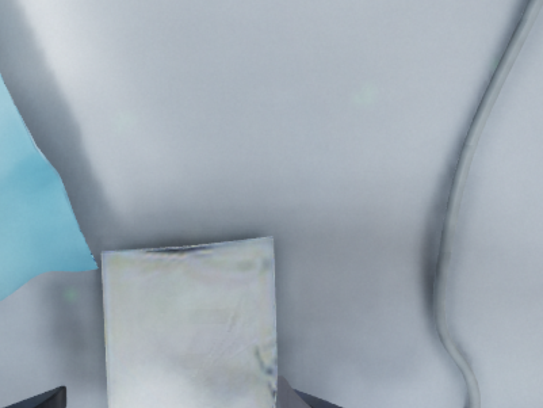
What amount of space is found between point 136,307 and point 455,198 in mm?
129

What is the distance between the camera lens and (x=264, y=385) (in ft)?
0.648

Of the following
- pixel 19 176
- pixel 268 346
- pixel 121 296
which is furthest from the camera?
pixel 268 346

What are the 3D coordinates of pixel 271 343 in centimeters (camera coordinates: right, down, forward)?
(-0.2, 5.8, 19.1)

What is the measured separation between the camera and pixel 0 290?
5.23 inches

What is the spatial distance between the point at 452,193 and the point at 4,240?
0.161 metres

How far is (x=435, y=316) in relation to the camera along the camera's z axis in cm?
21.0

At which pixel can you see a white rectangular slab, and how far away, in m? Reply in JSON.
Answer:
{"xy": [224, 335], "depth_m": 0.185}

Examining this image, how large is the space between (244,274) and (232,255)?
0.034ft

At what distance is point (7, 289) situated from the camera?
0.134 meters

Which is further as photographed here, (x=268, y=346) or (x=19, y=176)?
(x=268, y=346)

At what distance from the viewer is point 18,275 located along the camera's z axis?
0.135m

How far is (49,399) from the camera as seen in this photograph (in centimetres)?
14.6

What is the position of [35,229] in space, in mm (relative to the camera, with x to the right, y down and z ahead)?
(-77, 8, 133)

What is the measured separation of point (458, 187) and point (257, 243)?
7.6 centimetres

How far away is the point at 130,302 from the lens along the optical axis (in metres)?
0.173

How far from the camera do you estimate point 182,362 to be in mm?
185
